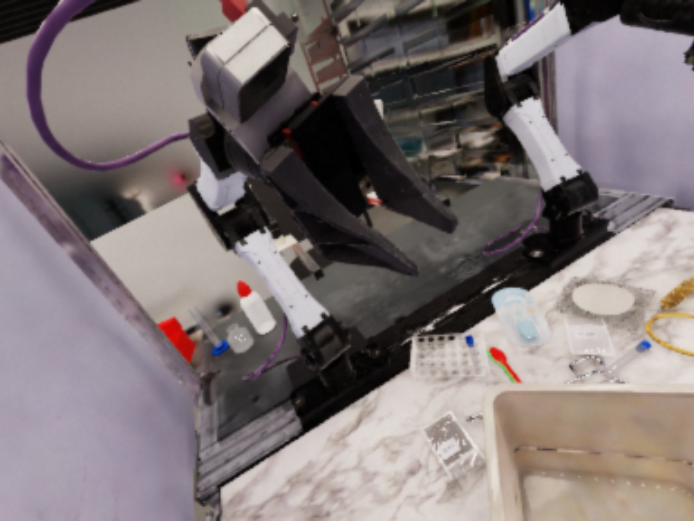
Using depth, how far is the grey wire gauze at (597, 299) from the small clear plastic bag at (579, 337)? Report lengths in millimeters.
99 millimeters
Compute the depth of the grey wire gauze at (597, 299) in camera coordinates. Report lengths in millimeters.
590 millimeters
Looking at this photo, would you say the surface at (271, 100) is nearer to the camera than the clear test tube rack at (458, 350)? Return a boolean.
True
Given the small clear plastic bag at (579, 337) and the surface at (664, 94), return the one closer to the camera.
The small clear plastic bag at (579, 337)
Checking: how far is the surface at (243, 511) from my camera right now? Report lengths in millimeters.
496 millimeters
